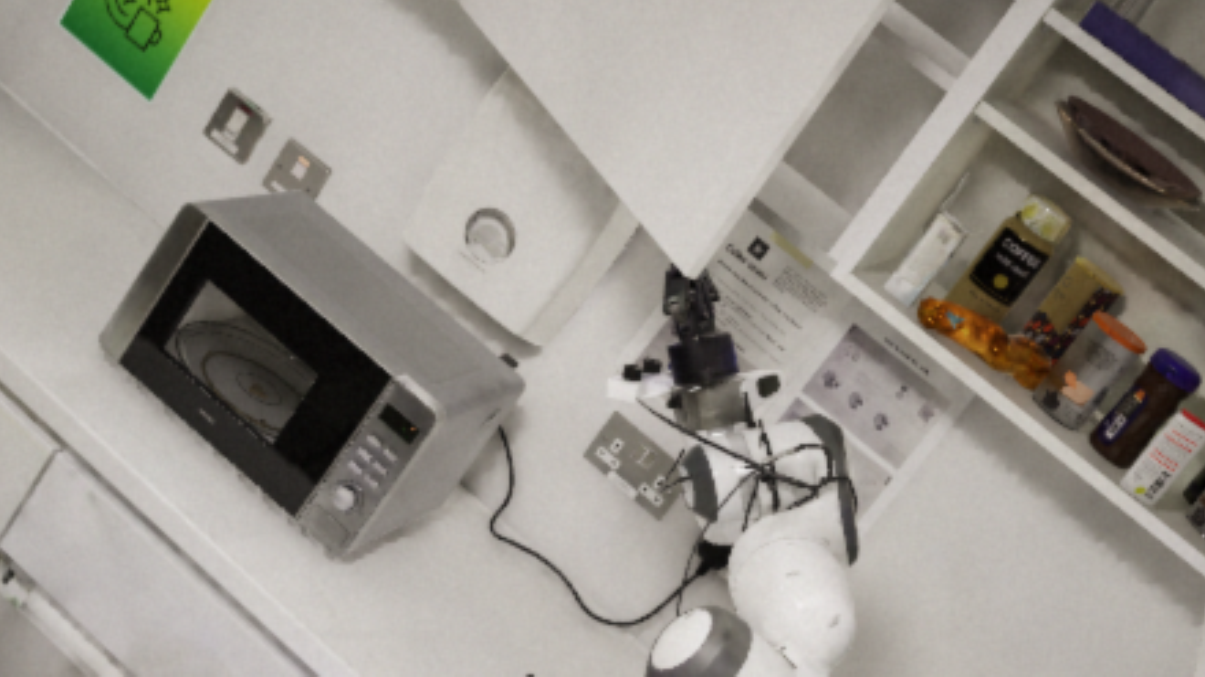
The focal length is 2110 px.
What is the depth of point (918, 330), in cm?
254.3
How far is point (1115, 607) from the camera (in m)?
2.754
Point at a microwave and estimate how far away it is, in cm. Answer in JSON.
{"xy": [409, 387], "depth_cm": 261.4}
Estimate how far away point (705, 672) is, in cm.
186.7
